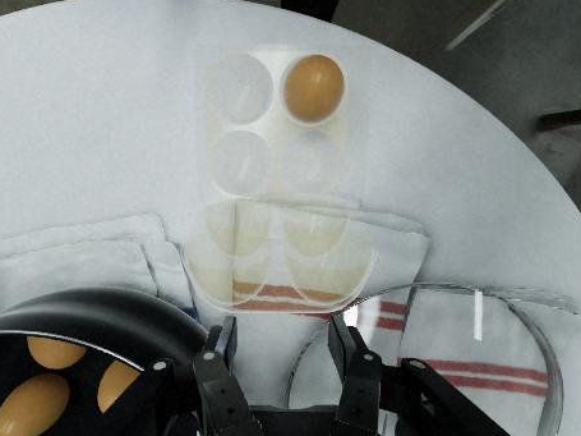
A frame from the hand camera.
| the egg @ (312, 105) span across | 39 mm |
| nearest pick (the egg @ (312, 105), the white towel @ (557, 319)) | the egg |
